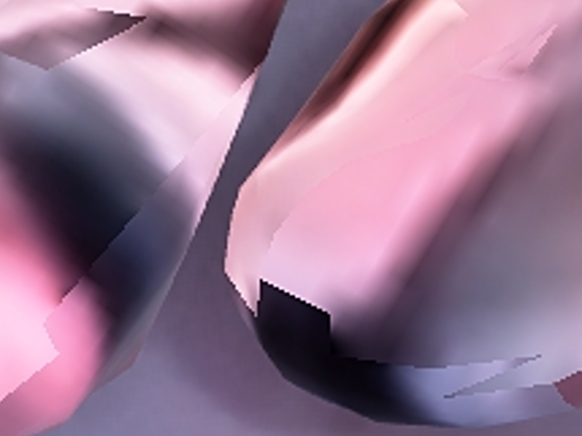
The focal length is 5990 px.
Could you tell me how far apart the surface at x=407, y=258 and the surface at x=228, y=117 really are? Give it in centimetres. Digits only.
2.1

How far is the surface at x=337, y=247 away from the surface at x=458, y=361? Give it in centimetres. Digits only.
1.4

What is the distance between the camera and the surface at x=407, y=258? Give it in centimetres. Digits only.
51.0

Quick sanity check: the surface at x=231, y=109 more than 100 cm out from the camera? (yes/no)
No

